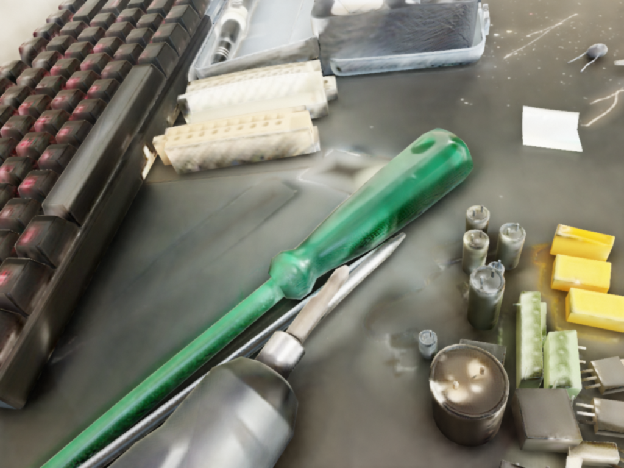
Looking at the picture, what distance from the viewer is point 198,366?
0.183 meters

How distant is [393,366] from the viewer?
0.577 ft

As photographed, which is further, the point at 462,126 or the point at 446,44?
the point at 446,44

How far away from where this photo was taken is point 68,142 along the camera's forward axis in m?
0.256

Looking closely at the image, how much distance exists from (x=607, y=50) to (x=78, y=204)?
0.280m

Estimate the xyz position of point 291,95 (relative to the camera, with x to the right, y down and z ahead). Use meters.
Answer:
(-0.012, -0.079, 0.277)

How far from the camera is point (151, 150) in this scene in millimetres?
277

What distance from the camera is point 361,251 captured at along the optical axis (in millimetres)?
199

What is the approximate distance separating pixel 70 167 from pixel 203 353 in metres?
0.123

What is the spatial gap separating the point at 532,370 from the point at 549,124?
0.135 m

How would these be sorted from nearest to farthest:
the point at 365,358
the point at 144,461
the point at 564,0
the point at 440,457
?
the point at 144,461 → the point at 440,457 → the point at 365,358 → the point at 564,0

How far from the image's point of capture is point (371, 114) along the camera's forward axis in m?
0.269

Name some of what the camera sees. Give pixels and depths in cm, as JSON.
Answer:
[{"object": "relay", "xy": [534, 420], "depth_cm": 14.2}, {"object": "long green screwdriver", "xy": [423, 172], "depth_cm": 20.3}, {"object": "cordless screwdriver", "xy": [206, 428], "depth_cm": 13.4}, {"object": "long green terminal", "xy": [534, 334], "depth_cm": 16.1}, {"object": "fat dark capacitor", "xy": [463, 381], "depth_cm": 14.0}, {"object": "beige terminal block", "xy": [223, 132], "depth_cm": 25.5}]

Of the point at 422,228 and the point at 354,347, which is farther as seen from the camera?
the point at 422,228

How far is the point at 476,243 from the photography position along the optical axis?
0.178m

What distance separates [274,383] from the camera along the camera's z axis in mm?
144

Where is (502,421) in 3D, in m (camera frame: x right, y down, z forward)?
(0.062, 0.061, 0.157)

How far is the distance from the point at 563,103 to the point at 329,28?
131 mm
